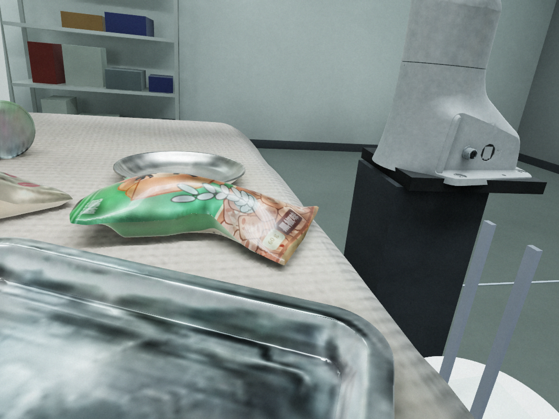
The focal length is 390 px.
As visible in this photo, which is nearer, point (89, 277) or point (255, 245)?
point (89, 277)

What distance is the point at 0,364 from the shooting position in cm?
17.1

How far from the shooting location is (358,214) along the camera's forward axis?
62.2 centimetres

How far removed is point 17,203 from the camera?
306 millimetres

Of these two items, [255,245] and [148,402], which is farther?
[255,245]

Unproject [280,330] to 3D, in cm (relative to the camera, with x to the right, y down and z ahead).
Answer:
(0.1, 6.1, 19.5)

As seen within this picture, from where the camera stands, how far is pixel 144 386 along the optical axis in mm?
165

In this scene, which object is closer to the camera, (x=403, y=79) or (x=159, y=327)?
(x=159, y=327)

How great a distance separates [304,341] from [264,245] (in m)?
0.094

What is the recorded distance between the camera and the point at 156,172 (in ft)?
1.492

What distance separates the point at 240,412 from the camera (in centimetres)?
15.6

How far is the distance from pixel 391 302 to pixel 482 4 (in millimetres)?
402

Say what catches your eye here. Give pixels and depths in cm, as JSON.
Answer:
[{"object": "wrapped snack", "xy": [8, 191], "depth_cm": 30.4}, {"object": "snack bag", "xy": [280, 223], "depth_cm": 28.7}]

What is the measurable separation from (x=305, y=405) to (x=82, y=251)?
15.8 cm

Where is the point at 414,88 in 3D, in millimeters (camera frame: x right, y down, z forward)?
(175, -156, 494)

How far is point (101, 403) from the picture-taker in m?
0.156

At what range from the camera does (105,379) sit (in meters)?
0.167

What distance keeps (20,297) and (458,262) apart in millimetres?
529
